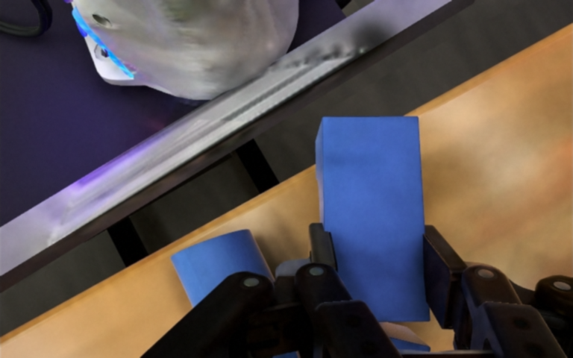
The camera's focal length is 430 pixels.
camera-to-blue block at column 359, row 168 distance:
15.7 centimetres.
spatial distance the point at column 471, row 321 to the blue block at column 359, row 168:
6.3 centimetres.
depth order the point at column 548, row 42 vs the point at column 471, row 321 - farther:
The point at column 548, row 42.
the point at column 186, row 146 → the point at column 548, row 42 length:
23.1 centimetres.
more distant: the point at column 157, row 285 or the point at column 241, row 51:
The point at column 241, row 51.
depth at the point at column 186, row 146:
30.8 centimetres.
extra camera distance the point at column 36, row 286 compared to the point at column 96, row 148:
88.4 centimetres.
